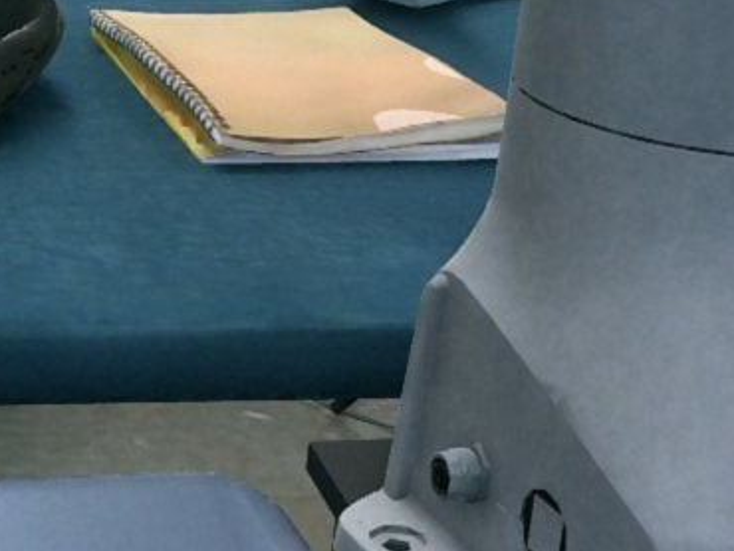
From where this photo was taken, how far away is the tan spiral notebook at 354,90?
About 103.3 cm.

Let me know the depth of the spot at pixel 681,254.
About 56.2 cm.

Say the depth of the spot at pixel 141,72.
About 106.6 cm.

In this image, is the spot at pixel 258,78 over 220 cm away from the camera? Yes or no?
No.

